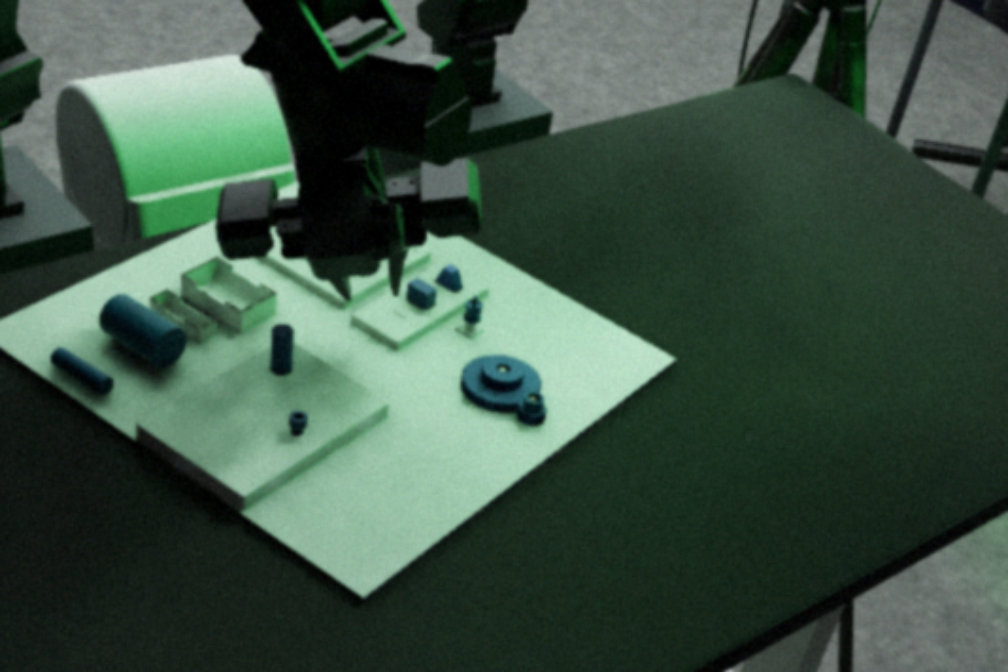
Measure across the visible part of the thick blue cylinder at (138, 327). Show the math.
Actual size ≈ 6.6 cm
Endpoints: (103, 305), (180, 354)
Apparent size = sqrt((180 - 103)^2 + (354 - 305)^2) = 91 px
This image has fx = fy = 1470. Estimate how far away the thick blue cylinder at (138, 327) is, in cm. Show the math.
Depth = focal length * actual size / apparent size = 1470 * 6.6 / 91 = 106.6 cm
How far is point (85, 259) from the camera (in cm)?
118.4
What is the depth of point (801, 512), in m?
1.115
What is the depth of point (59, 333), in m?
1.103
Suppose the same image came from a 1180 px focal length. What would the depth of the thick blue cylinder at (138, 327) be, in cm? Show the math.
Depth = focal length * actual size / apparent size = 1180 * 6.6 / 91 = 85.6 cm
